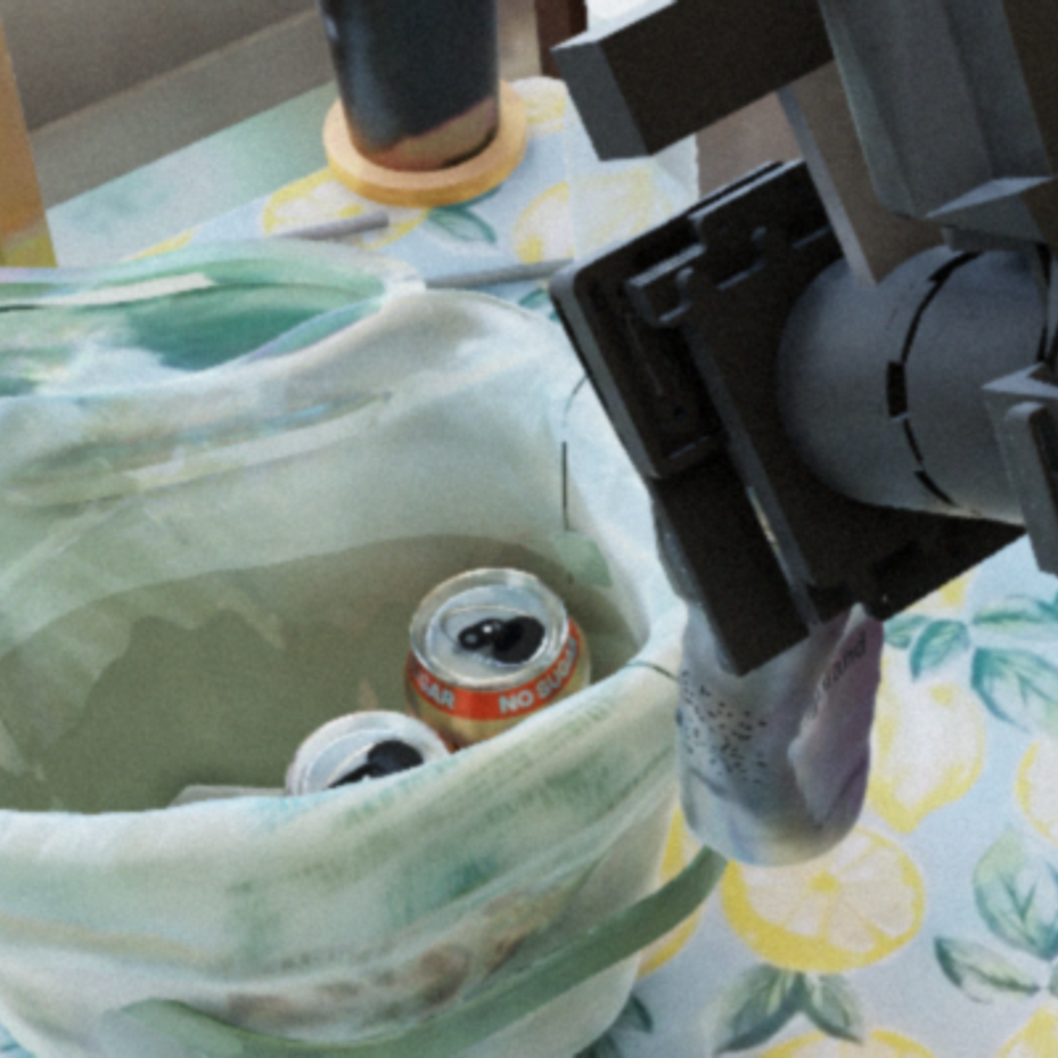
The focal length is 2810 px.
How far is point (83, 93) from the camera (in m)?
2.489
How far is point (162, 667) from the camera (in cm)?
100.7
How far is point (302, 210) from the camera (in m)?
1.352
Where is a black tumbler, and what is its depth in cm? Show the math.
Location: (398, 109)
Opposite edges: (333, 106), (518, 95)
Size in the image = √((518 − 333)² + (106 − 95)²) = 185 px
Actual size ≈ 9.1 cm
Distance from the camera = focal length × actual size ÷ size in the image = 2810 × 9.1 ÷ 185 = 138.2 cm
